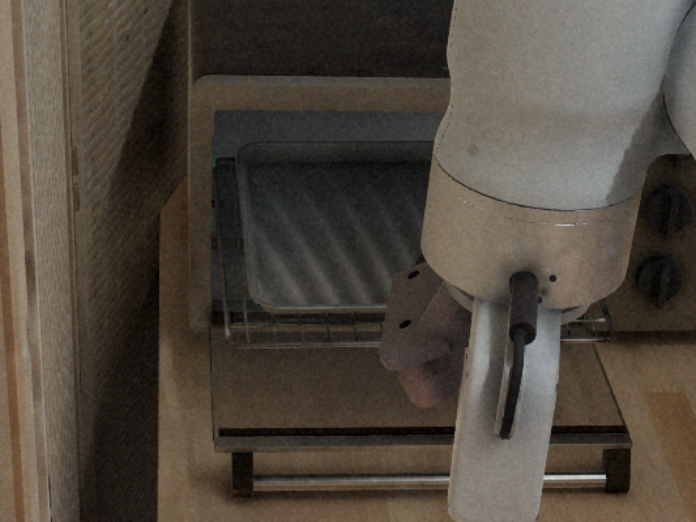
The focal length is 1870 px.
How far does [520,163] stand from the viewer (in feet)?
2.399

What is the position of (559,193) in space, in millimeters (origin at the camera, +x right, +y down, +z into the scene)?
(83, -26, 733)

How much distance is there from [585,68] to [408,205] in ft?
2.343

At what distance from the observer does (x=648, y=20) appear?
2.320 ft

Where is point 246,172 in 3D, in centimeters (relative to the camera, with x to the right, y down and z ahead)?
(-7.8, -6.8, 143.5)

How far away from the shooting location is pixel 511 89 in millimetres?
716

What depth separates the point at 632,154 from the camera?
29.37 inches

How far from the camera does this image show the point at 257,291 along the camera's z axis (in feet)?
4.305

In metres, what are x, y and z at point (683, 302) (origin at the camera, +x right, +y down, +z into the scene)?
(0.260, 0.032, 1.447)

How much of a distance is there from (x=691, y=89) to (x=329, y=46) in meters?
0.708

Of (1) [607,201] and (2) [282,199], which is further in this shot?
(2) [282,199]

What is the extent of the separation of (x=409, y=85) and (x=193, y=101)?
0.511 feet

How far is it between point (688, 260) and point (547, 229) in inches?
28.15

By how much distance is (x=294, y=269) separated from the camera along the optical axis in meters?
1.344

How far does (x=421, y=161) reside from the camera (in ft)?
4.808

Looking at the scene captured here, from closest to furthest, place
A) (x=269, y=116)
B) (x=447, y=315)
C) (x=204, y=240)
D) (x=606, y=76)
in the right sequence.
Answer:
(x=606, y=76) < (x=447, y=315) < (x=204, y=240) < (x=269, y=116)

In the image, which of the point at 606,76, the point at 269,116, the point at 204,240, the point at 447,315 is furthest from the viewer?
the point at 269,116

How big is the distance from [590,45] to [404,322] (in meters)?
0.177

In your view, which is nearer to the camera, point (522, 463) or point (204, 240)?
point (522, 463)

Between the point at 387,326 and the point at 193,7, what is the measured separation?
684 mm

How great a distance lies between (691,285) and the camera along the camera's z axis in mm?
1441

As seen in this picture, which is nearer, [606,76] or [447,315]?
[606,76]

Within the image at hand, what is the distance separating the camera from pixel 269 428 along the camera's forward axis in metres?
1.282
